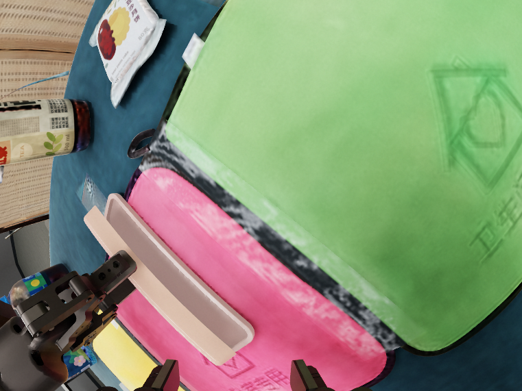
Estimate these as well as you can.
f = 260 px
- Right or left: which way to slide the gripper toward the dark brown bottle at (63, 128)?
- left
- The white snack packet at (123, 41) sits on which side of the fingers, left or right?
- left
- Teleop question: on the wrist feed, do I drive up or down to aim at the white snack packet?
- up
- Looking at the image, is the long pink box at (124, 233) situated on the gripper's left or right?
- left
